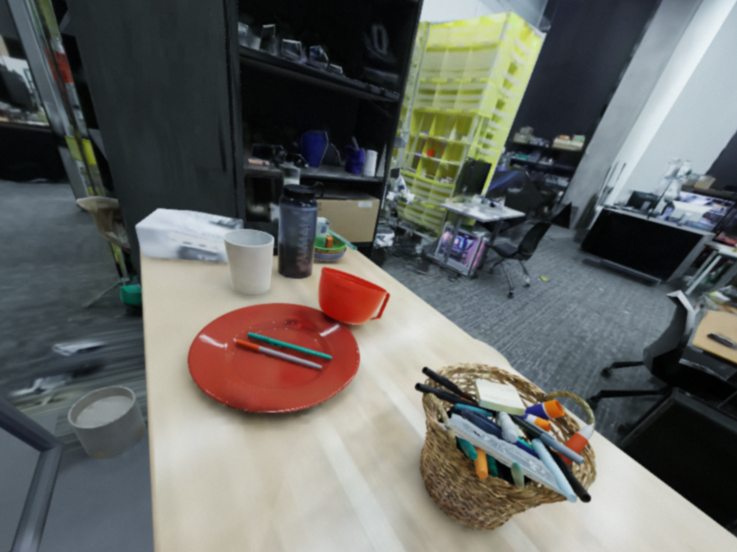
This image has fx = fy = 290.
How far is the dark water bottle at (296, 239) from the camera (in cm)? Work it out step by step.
Actual size ~ 18.7 cm
Endpoints: (296, 278), (298, 200)
Apparent size = sqrt((298 - 296)**2 + (278 - 200)**2) = 78 px
Distance from the camera = focal length * actual size / apparent size = 290 * 18.7 / 78 = 69.5 cm
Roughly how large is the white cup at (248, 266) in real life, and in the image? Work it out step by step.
Actual size ~ 14.8 cm
Endpoints: (248, 229), (248, 295)
Apparent size = 295 - 229 = 66 px
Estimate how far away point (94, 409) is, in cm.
117.2
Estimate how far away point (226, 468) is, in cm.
32.9
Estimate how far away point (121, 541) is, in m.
0.963
